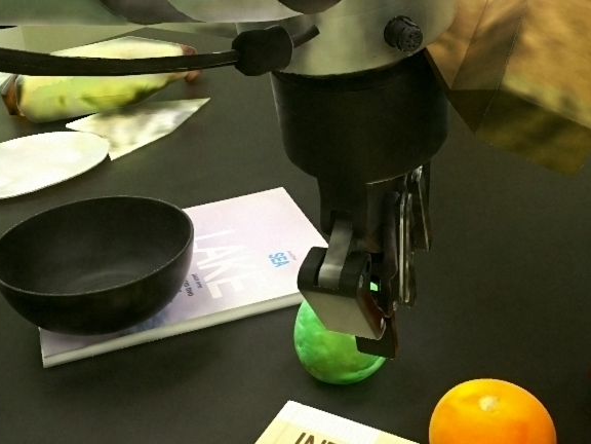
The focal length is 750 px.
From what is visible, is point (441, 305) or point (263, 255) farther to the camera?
point (263, 255)

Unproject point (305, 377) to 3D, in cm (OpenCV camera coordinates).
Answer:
(0.7, 11.9, 57.2)

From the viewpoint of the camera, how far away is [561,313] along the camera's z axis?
0.630 meters

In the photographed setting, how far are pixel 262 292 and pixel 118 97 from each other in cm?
57.7

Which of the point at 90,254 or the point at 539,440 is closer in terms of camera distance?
the point at 539,440

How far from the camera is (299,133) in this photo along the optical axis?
30.7 centimetres

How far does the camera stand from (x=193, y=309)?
63.9cm

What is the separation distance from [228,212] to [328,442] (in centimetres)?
39.2

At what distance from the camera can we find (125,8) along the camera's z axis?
18.1 centimetres

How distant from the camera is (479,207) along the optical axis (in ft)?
2.668

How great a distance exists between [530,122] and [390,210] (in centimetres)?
10.7

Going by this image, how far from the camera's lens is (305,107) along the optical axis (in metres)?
0.294

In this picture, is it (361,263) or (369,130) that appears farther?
(361,263)

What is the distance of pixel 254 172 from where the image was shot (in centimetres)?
92.9

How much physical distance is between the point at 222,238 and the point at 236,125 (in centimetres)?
36.5

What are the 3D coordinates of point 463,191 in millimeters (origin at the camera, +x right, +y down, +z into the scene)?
(190, -34, 849)

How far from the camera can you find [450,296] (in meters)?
0.661

